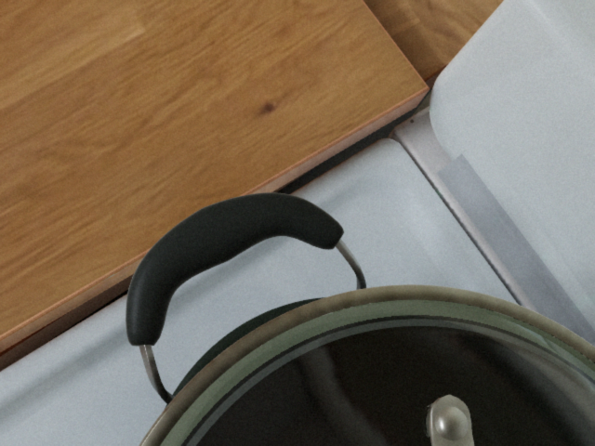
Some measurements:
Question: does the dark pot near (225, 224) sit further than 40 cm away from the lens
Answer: nope

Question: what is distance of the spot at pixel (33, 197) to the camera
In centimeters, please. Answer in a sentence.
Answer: From the viewpoint of this photo, the spot at pixel (33, 197) is 28.4 cm away.

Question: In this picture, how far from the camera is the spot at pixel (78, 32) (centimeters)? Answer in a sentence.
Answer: The distance between the lens and the spot at pixel (78, 32) is 30.4 cm.

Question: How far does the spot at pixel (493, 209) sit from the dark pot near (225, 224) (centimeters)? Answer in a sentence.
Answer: The estimated distance from the spot at pixel (493, 209) to the dark pot near (225, 224) is 17.8 cm.

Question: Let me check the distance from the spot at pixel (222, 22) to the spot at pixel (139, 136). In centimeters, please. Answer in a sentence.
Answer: Going straight from the spot at pixel (222, 22) to the spot at pixel (139, 136) covers 7.5 cm.

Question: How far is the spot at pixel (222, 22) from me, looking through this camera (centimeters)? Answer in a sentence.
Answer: From where the picture was taken, the spot at pixel (222, 22) is about 31.4 cm away.

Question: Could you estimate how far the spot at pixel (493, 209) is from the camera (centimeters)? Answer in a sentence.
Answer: The distance from the camera to the spot at pixel (493, 209) is 32.7 cm.

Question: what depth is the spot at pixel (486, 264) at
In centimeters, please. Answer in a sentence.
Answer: The camera depth at the spot at pixel (486, 264) is 32.5 cm.

